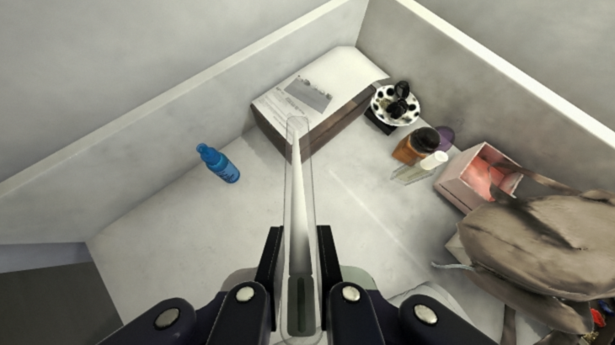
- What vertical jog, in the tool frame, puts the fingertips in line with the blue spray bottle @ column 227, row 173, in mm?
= down: 23
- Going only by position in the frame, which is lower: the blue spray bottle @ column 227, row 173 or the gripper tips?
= the gripper tips
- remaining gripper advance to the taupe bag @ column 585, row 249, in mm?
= 85
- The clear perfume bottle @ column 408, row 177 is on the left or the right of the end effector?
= right
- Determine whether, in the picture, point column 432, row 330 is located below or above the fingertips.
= below
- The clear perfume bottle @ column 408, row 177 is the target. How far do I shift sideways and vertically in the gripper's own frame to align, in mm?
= right: 179, down: 34
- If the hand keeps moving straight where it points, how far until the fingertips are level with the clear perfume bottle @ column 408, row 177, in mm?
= 230
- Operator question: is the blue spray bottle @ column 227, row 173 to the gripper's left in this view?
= yes
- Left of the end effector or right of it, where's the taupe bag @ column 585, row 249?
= right
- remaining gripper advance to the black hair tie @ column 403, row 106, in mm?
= 297
